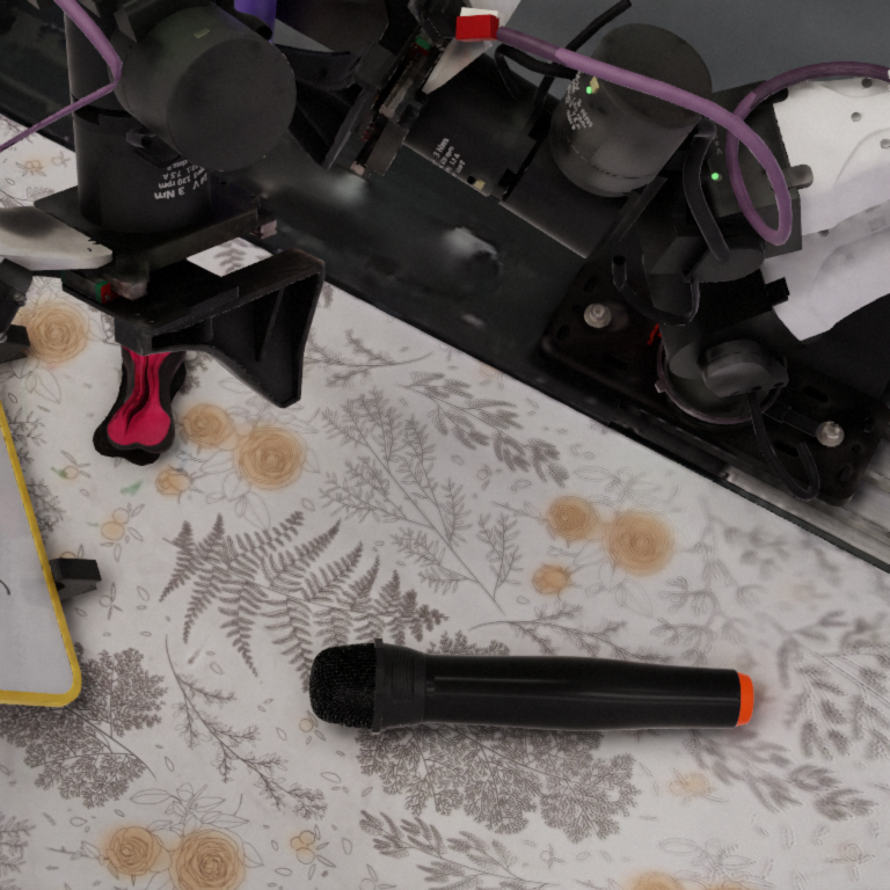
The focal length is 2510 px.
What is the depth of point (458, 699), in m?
1.34
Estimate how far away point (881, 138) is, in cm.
119.5
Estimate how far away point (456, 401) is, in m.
1.45
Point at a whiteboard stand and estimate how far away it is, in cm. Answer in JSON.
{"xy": [82, 575], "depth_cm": 136.5}
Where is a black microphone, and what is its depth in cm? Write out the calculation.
Pixel: (646, 691)
Edge pixels: (309, 686), (752, 686)
Size in pixels = 752 - 309 = 443 px
Actual size: about 24.0 cm
Depth = focal length * actual size / size in pixels = 2510 * 24.0 / 443 = 136.0 cm
